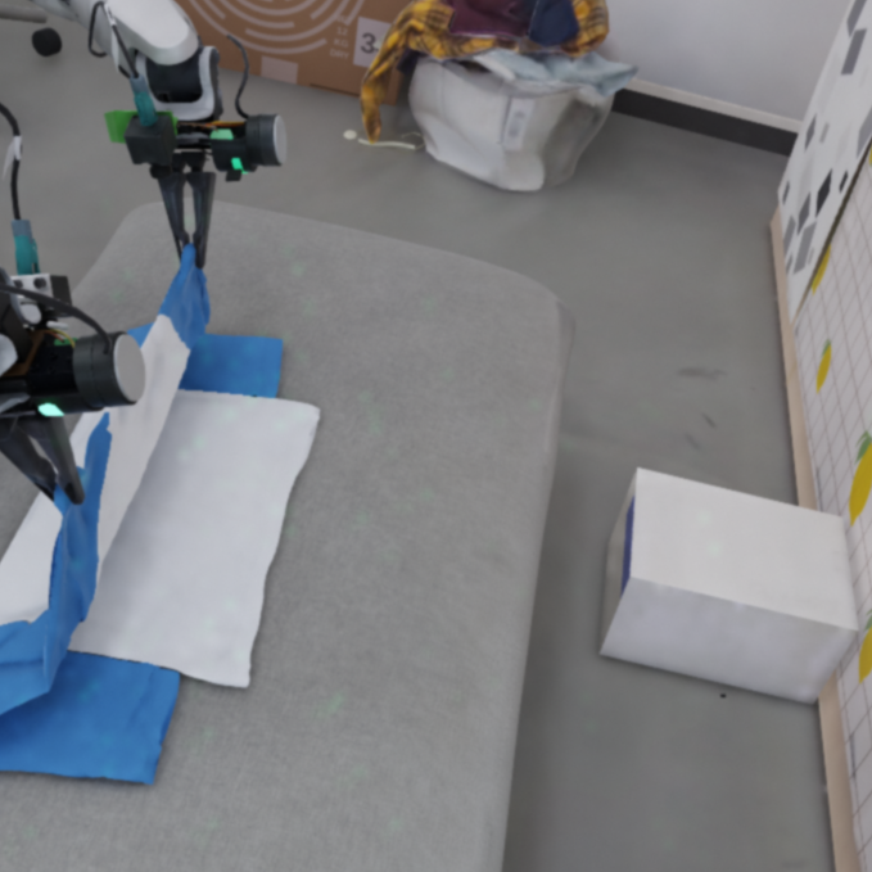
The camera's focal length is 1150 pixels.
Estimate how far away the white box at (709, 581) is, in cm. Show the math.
Real size ≈ 31.9 cm
Opposite edges: (607, 558), (856, 616)
Apparent size = √((856 - 607)² + (616 - 558)²) = 256 px
Distance = focal length × real size / apparent size = 1150 × 31.9 / 256 = 143.3 cm
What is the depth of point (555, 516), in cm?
161.4
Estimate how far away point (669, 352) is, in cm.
198.6
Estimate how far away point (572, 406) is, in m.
1.81
